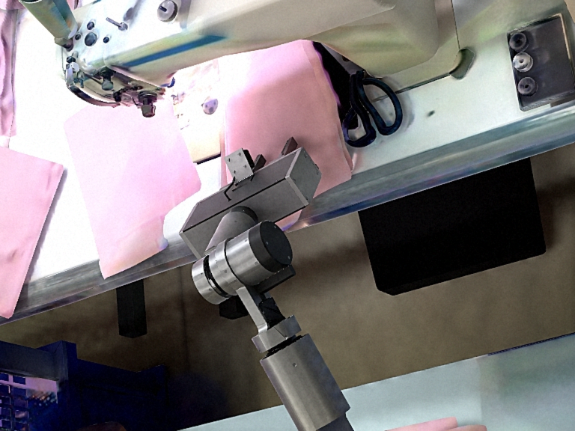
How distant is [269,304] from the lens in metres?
1.474

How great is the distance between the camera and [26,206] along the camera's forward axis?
198.2cm

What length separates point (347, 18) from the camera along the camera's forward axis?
1.569 m

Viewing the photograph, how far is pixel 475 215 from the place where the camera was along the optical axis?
2.340m

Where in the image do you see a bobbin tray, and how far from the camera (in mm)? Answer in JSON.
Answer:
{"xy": [549, 65], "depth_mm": 1591}

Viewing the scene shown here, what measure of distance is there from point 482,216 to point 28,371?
81.5cm

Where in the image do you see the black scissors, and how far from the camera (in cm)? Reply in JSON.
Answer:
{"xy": [356, 73], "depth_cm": 172.2}

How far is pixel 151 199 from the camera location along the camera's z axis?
6.133 ft

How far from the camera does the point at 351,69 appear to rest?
1.731 m

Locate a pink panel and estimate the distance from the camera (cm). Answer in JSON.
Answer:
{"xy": [113, 147], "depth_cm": 192.9}

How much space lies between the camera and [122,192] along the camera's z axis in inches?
74.82

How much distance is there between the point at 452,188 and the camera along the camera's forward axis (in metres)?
2.361

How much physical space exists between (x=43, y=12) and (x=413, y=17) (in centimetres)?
43.1

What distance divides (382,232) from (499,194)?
224 millimetres

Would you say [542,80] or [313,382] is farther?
[542,80]

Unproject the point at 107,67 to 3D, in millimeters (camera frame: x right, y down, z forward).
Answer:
(-215, -177, 1672)

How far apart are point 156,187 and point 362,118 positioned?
1.064ft

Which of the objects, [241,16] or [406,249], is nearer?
[241,16]

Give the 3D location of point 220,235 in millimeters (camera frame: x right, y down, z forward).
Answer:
(-73, 22, 1532)

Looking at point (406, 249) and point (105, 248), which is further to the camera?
point (406, 249)
